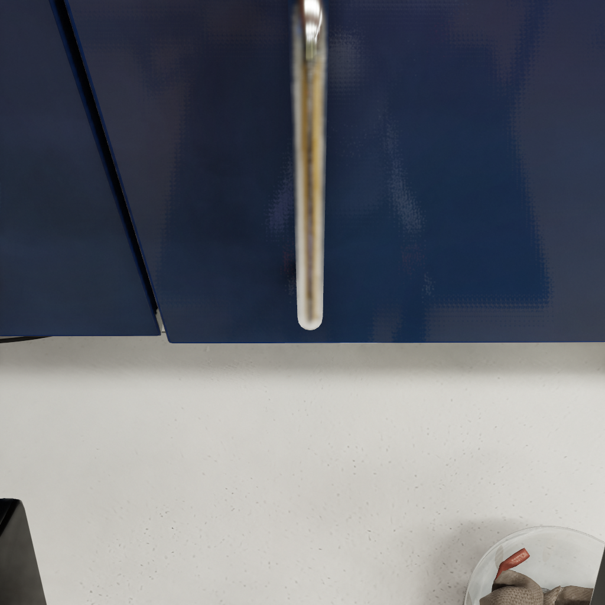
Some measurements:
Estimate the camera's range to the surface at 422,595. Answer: 74 centimeters.
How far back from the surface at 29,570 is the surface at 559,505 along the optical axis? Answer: 71 centimeters.
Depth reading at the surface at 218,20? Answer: 15 centimeters.
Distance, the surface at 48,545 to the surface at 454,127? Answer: 75 centimeters.
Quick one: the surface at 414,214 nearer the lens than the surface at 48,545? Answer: Yep.
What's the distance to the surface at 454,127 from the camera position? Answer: 17 centimeters.
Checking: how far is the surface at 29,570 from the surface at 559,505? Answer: 81 centimeters.
